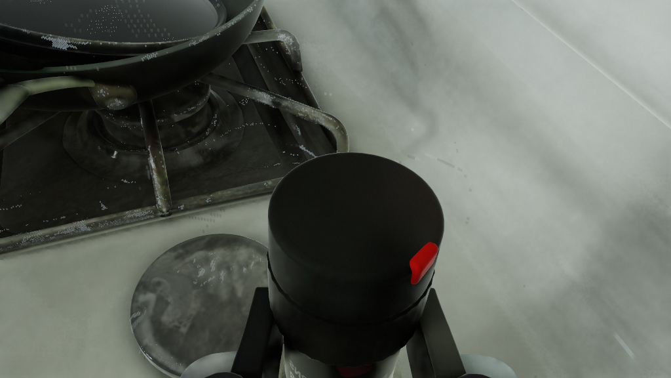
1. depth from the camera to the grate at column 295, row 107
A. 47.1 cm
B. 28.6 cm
B.
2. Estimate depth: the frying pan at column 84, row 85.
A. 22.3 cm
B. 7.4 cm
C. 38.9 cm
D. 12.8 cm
A.
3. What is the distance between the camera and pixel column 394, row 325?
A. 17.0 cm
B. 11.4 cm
B.
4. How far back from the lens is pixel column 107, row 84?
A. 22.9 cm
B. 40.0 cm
A.
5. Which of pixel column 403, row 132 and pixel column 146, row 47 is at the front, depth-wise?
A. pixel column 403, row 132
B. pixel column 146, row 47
B.
